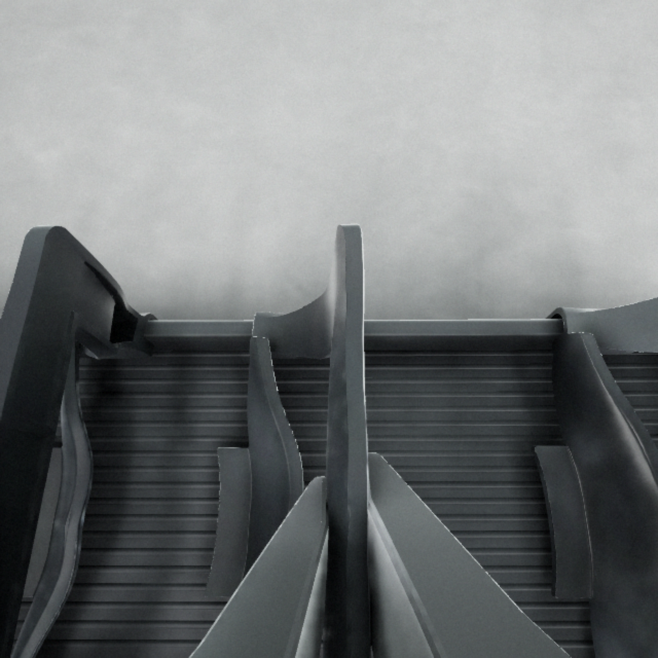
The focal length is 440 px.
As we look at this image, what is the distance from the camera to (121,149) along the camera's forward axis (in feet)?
0.703

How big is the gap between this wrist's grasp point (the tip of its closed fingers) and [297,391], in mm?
59

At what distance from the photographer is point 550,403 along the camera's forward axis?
13.3 cm

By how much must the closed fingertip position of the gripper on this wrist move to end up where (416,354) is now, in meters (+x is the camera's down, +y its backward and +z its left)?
(-0.022, -0.060, -0.025)

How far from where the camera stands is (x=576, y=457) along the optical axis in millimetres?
120

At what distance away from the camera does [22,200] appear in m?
0.206

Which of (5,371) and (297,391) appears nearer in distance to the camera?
(5,371)

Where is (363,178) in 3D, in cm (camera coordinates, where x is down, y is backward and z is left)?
(-7.2, -20.9, -1.7)

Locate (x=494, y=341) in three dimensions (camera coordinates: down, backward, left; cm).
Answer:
(0.4, -13.1, -5.0)

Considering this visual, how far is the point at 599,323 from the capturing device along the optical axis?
12.1 cm

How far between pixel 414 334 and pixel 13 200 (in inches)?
7.91

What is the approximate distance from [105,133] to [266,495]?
199mm

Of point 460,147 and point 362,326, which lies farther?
point 460,147

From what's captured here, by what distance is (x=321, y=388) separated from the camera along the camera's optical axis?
135mm

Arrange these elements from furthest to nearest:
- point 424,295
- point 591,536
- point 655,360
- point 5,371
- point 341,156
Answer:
point 341,156
point 424,295
point 655,360
point 591,536
point 5,371

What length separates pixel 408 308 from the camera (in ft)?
0.622

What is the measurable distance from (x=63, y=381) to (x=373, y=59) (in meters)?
0.227

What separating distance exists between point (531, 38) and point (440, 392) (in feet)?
0.710

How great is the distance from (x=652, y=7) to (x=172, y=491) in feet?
1.110

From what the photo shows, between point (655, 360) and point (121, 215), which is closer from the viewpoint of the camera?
point (655, 360)

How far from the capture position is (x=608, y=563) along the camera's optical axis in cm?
11.0

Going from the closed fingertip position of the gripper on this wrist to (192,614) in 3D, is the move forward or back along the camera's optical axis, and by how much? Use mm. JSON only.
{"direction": "forward", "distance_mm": 38}

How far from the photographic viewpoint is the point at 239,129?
0.218m

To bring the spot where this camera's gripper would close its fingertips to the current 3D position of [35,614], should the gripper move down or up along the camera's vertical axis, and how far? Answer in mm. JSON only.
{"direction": "down", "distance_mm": 37}

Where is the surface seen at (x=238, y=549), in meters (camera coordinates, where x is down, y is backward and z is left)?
(0.059, -0.117, 0.024)

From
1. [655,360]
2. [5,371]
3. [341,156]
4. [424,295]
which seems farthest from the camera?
[341,156]

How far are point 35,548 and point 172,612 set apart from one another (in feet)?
0.133
